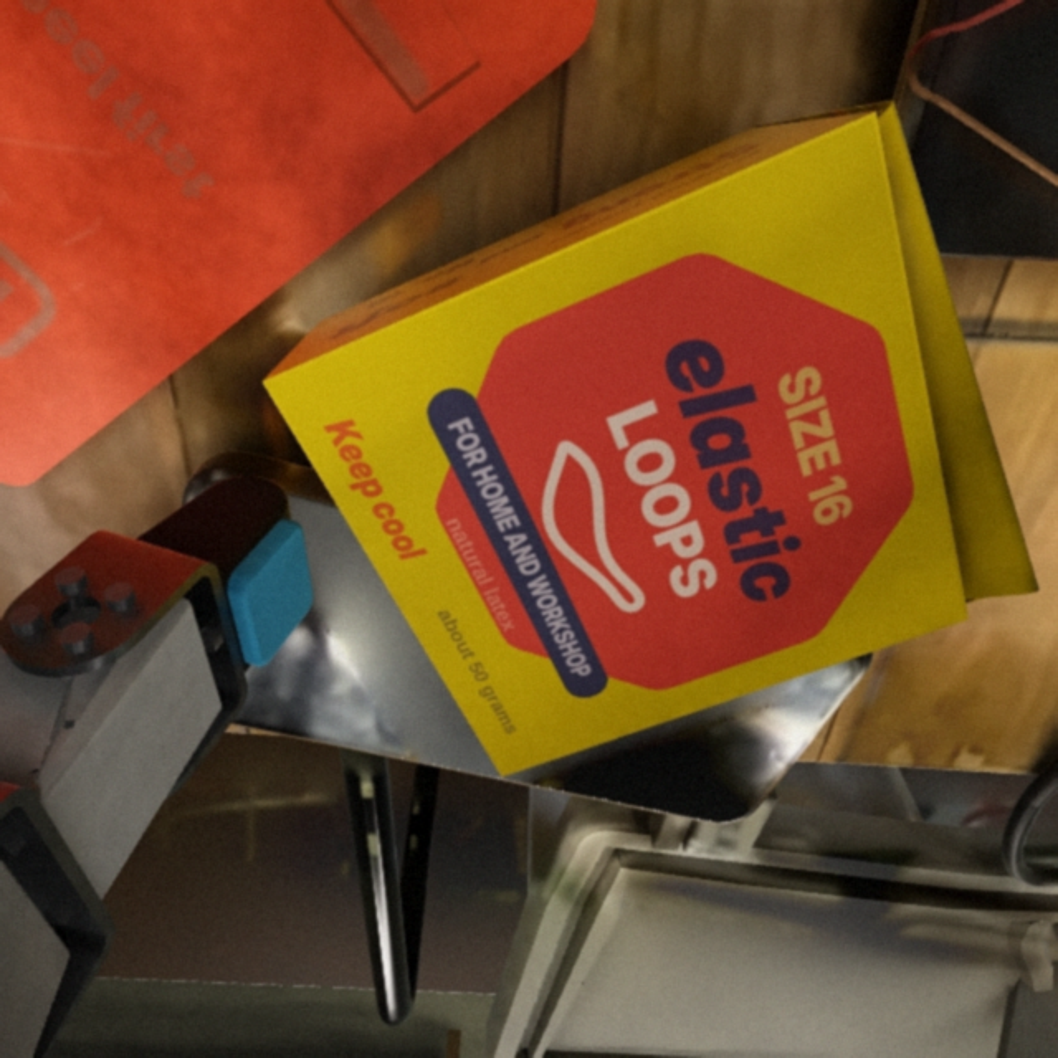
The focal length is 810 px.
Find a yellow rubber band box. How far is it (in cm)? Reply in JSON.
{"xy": [728, 379], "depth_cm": 11.0}
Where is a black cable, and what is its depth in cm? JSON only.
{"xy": [1022, 809], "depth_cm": 24.0}
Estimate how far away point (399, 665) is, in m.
0.195
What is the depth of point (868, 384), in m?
0.112
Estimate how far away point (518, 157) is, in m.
0.140
